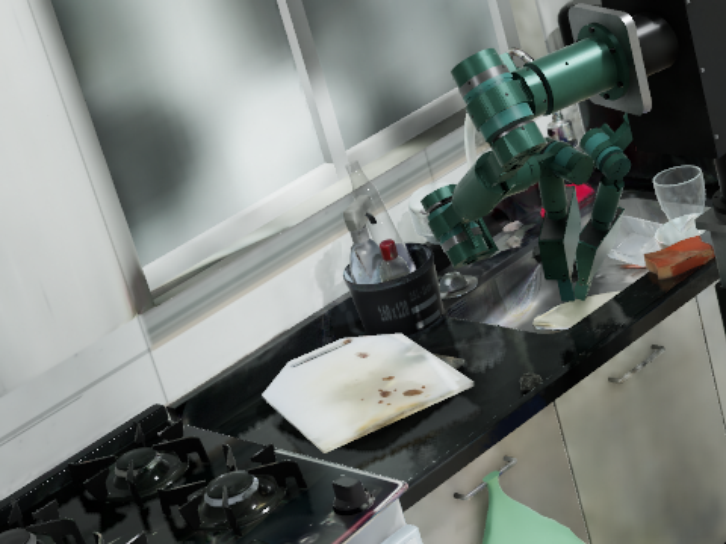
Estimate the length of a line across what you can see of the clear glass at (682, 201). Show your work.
True span: about 8.3 cm
Endpoints: (661, 207), (704, 196)
Apparent span = sqrt((704 - 661)^2 + (207 - 196)^2) = 44 px
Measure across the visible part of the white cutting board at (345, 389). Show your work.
True span: about 27.7 cm
Endpoints: (284, 417), (429, 352)
Apparent span = sqrt((429 - 284)^2 + (417 - 352)^2) = 159 px
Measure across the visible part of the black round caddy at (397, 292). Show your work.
True span: about 15.3 cm
Endpoints: (357, 308), (436, 278)
Apparent span = sqrt((436 - 357)^2 + (308 - 278)^2) = 85 px
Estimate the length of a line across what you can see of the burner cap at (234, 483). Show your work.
True span: about 7.7 cm
Endpoints: (205, 493), (254, 477)
Apparent span = sqrt((254 - 205)^2 + (493 - 477)^2) = 52 px
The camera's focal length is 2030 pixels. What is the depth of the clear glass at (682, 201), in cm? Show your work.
Distance = focal length * true span / apparent span = 2030 * 8.3 / 44 = 382.9 cm
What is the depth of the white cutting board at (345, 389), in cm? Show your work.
Distance = focal length * true span / apparent span = 2030 * 27.7 / 159 = 353.7 cm
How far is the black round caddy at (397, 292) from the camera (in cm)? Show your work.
Distance = focal length * true span / apparent span = 2030 * 15.3 / 85 = 365.4 cm
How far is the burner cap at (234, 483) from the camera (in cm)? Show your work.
Distance = focal length * true span / apparent span = 2030 * 7.7 / 52 = 300.6 cm
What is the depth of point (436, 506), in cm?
320.9
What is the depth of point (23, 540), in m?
3.090
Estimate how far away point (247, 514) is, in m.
3.056
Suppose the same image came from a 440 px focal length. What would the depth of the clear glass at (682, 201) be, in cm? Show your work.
Distance = focal length * true span / apparent span = 440 * 8.3 / 44 = 83.0 cm
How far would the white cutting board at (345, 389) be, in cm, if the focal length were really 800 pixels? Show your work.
Distance = focal length * true span / apparent span = 800 * 27.7 / 159 = 139.4 cm
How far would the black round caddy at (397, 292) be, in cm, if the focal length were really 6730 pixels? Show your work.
Distance = focal length * true span / apparent span = 6730 * 15.3 / 85 = 1211.4 cm
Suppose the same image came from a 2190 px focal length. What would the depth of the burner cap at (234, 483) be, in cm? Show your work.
Distance = focal length * true span / apparent span = 2190 * 7.7 / 52 = 324.3 cm
